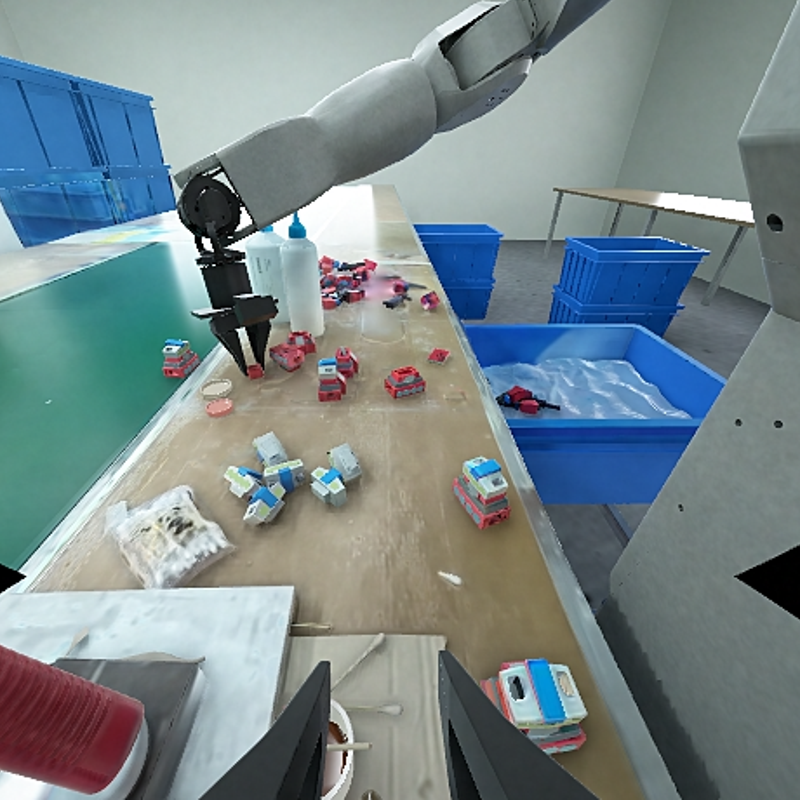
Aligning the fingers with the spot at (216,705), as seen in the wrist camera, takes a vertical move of 10 cm down.
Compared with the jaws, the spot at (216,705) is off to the left.
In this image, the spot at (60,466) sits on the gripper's left.
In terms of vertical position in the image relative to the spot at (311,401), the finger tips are further down.
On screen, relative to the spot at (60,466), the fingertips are lower.
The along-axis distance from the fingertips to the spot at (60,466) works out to 28 cm.
